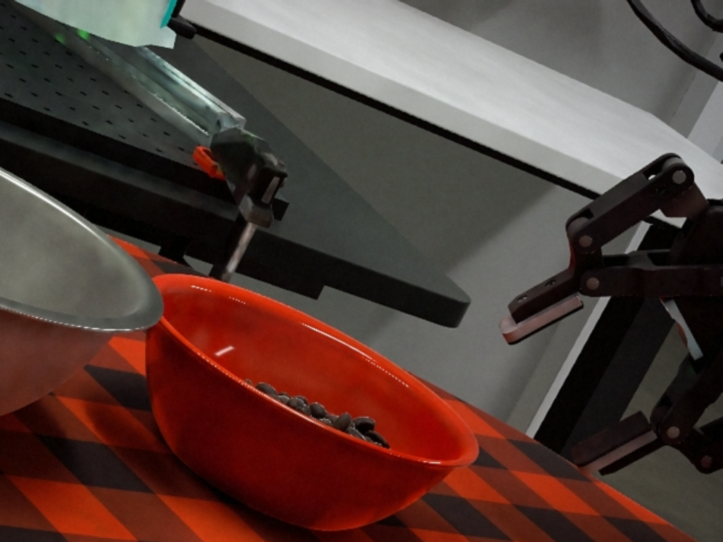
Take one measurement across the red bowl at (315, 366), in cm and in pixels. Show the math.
Actual size ≈ 13.5 cm
Edge pixels: (145, 344), (432, 487)
Size in the image = √((432 - 145)² + (487 - 344)²) = 321 px
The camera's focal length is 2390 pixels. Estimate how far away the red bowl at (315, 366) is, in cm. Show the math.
Distance = focal length × actual size / size in the image = 2390 × 13.5 / 321 = 100.5 cm
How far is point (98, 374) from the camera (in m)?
1.076
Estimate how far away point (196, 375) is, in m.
0.980
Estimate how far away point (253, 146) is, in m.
1.385
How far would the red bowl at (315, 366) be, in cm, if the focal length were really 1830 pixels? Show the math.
Distance = focal length × actual size / size in the image = 1830 × 13.5 / 321 = 77.0 cm
